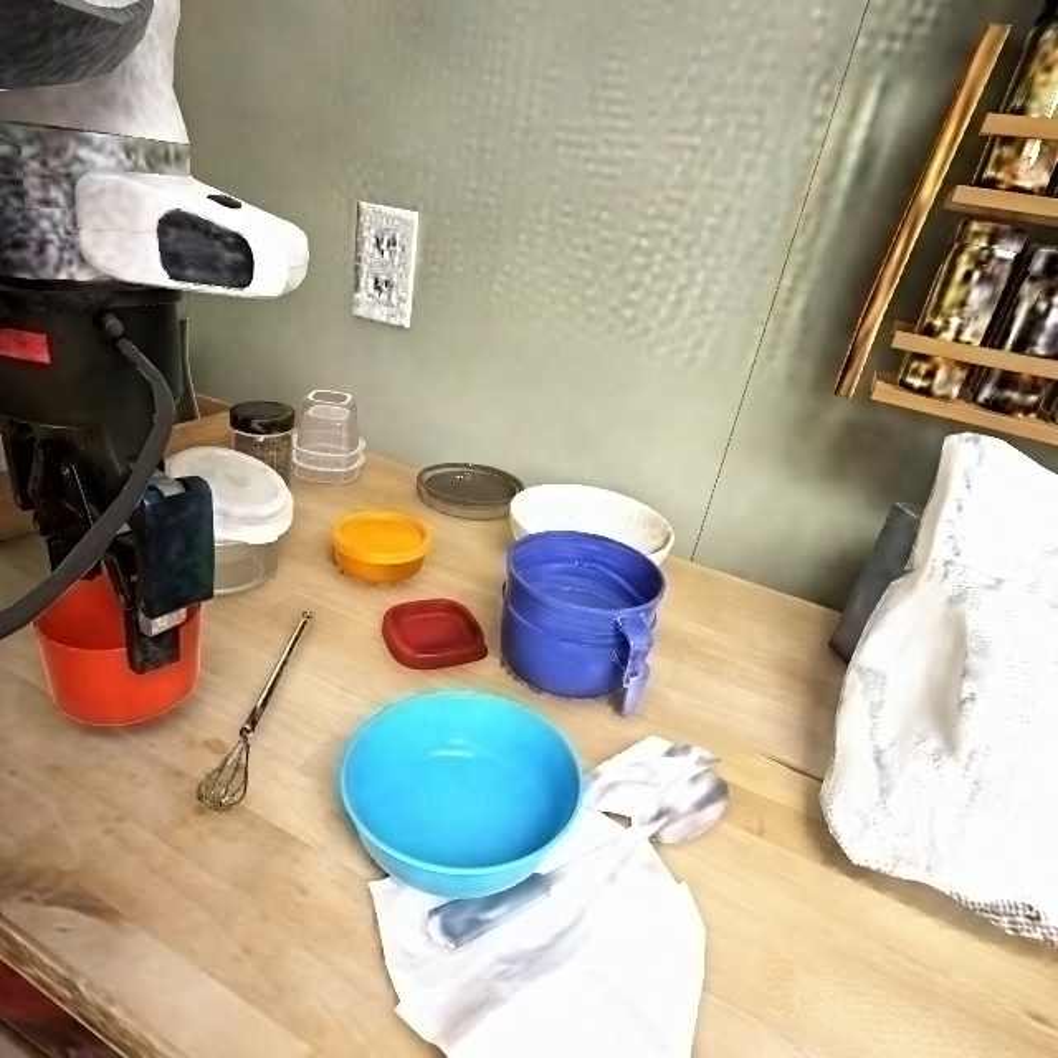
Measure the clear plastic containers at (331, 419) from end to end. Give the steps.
Physical size ≈ 7.7 cm
Edges: (326, 467), (334, 391)
Size in pixels = √((334 − 326)² + (467 − 391)²) = 76 px
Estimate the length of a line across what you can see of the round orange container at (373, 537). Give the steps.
Physical size ≈ 7.7 cm
Edges: (332, 537), (431, 537)
Size in pixels = 431 − 332 = 99 px
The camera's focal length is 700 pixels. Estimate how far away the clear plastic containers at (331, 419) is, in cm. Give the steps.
Depth = focal length × physical size ÷ size in pixels = 700 × 7.7 ÷ 76 = 70.9 cm
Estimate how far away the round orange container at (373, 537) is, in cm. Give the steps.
Depth = focal length × physical size ÷ size in pixels = 700 × 7.7 ÷ 99 = 54.4 cm
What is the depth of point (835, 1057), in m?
0.286
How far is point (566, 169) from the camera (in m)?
0.610
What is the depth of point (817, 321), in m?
0.572
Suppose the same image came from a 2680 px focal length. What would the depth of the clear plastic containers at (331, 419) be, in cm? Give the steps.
Depth = focal length × physical size ÷ size in pixels = 2680 × 7.7 ÷ 76 = 271.5 cm
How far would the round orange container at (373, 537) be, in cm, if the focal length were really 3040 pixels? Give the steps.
Depth = focal length × physical size ÷ size in pixels = 3040 × 7.7 ÷ 99 = 236.4 cm
